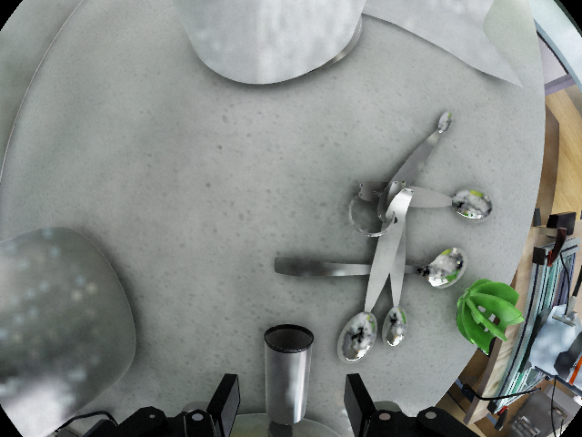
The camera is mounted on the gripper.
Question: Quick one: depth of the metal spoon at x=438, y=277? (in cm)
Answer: 14.7 cm

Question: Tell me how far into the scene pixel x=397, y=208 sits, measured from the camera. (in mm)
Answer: 144 mm

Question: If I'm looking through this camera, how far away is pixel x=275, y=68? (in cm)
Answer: 12.8 cm

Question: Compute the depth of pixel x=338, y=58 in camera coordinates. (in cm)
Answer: 14.5 cm

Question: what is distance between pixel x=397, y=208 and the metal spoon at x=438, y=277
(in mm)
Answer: 63 mm

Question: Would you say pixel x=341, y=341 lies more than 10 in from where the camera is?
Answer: no

